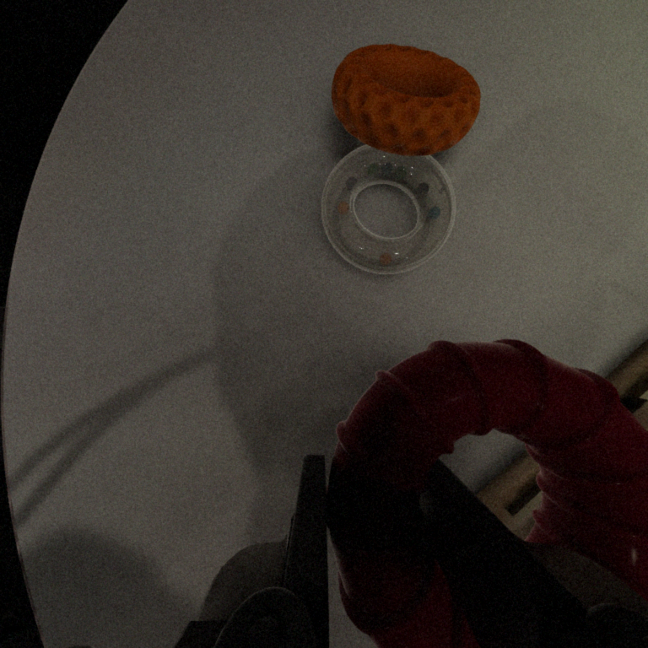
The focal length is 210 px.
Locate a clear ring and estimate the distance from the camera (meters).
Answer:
(429,206), 0.125 meters

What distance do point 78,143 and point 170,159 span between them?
0.064 metres

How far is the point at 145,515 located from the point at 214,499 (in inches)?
1.61

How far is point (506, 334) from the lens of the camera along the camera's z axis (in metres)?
0.137

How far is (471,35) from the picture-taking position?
159 mm

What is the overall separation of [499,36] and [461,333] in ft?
0.765

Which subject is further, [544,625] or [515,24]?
[515,24]

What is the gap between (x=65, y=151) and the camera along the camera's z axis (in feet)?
0.466

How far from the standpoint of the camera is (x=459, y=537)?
4.5cm

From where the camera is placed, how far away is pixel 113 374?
0.129 m

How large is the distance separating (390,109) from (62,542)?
0.298 m

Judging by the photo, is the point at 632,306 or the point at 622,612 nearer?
the point at 622,612

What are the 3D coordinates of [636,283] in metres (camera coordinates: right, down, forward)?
(0.216, -0.028, 0.143)

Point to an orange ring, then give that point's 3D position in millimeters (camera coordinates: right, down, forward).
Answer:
(400,84), at (50, -158, 136)

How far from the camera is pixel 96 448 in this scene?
12.5 cm

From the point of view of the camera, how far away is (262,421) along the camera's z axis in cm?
12.8

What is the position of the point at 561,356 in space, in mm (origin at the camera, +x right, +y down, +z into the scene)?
(157, 22, 137)

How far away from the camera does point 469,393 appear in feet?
0.168

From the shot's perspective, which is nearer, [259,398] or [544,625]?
[544,625]
